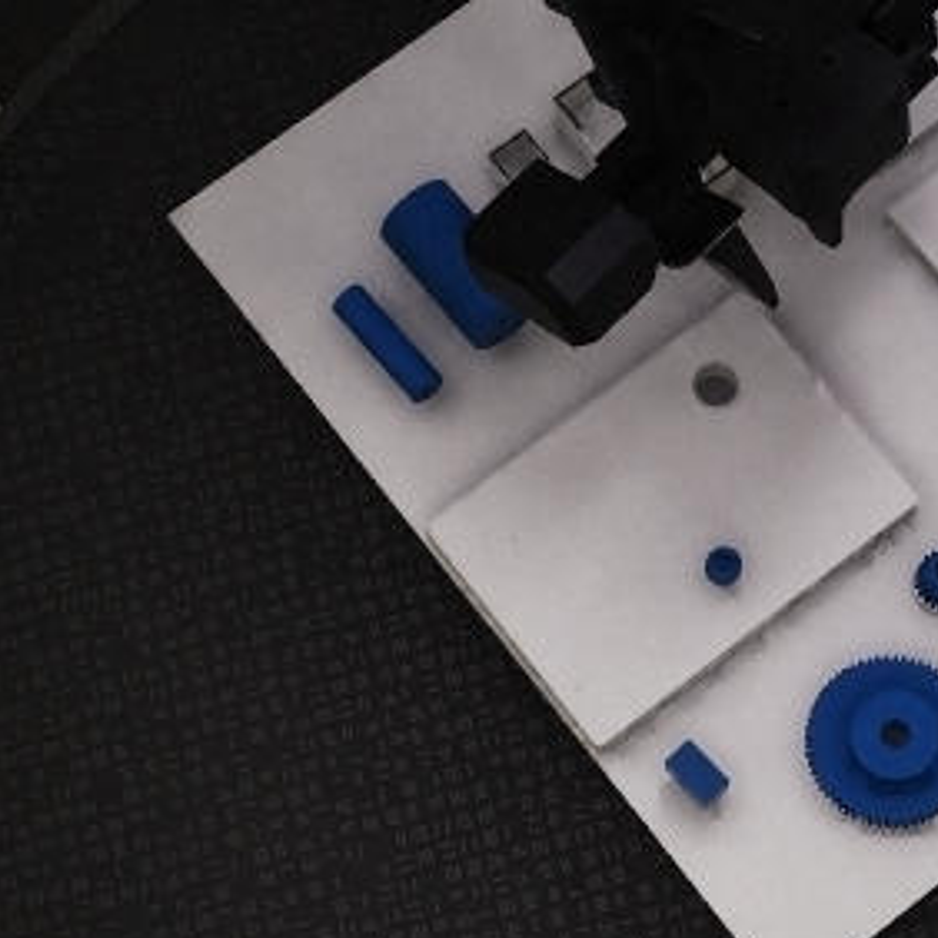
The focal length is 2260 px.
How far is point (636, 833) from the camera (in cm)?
82.3
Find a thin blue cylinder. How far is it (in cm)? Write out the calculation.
Position in the image: (364, 314)
Edge pixels: (342, 292), (432, 394)
Apparent size = sqrt((432 - 342)^2 + (394 - 292)^2) = 136 px
True size: about 5.2 cm
Depth = focal length * true size / apparent size = 2260 * 5.2 / 136 = 86.4 cm
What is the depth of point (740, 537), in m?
0.829
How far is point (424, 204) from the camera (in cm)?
84.2
